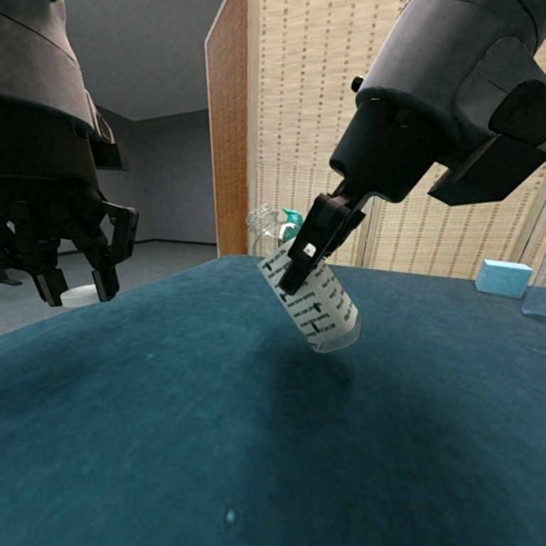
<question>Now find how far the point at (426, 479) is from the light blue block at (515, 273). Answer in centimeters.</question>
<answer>About 54.9 centimetres</answer>
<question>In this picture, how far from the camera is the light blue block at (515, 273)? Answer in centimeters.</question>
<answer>About 43.2 centimetres</answer>
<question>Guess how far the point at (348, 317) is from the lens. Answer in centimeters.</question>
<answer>About 19.6 centimetres</answer>
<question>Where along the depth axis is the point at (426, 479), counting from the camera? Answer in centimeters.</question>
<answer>About 13.7 centimetres</answer>
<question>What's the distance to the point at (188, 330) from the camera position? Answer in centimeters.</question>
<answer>About 30.1 centimetres</answer>
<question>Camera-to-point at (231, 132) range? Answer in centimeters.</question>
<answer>About 85.7 centimetres</answer>
